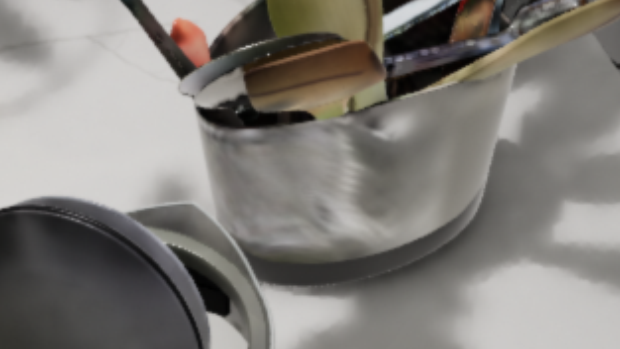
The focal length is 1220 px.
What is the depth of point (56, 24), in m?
0.977
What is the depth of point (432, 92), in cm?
68.3
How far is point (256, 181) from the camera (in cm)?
71.8
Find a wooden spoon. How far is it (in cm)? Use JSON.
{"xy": [571, 24], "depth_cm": 62.7}
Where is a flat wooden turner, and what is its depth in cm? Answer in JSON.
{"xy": [325, 96], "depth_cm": 59.7}
